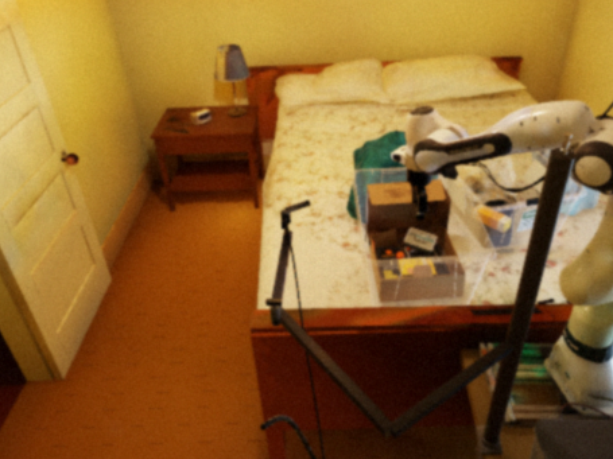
The true length of the pillow at column 426, row 73, not its pixel size, is 75 centimeters.
The pillow at column 426, row 73 sits 297 centimeters from the camera.
distance from the bedside lamp at column 227, row 72 to the pillow at column 426, row 73 is roughly 123 centimeters
The bedside lamp at column 227, row 72 sits 316 centimeters from the camera.
